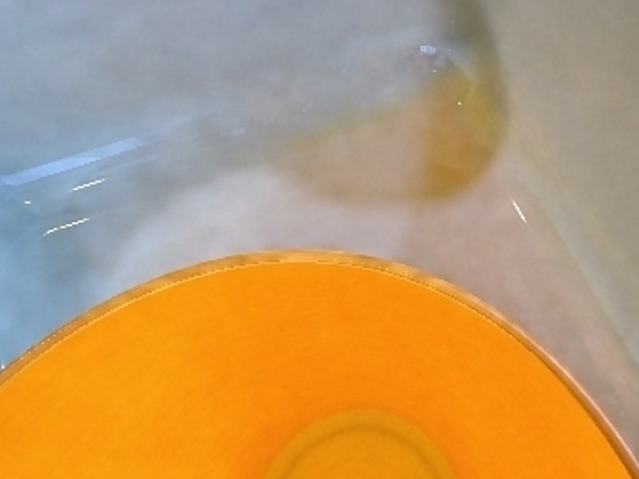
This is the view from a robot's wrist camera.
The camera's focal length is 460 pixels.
Depth-wise, which is further back, the spot at pixel column 324, row 379 or the spot at pixel column 387, row 318?
Farther: the spot at pixel column 324, row 379
Depth-wise, which is further back, the spot at pixel column 276, row 381 or the spot at pixel column 293, row 428?
Farther: the spot at pixel column 293, row 428
Depth-wise, which is further back, the spot at pixel column 398, row 331 or the spot at pixel column 451, row 436?
Farther: the spot at pixel column 451, row 436
depth from camera for the spot at pixel column 307, row 398
I need it in inches.
The camera is 4.3 inches from the spot at pixel column 307, row 398.
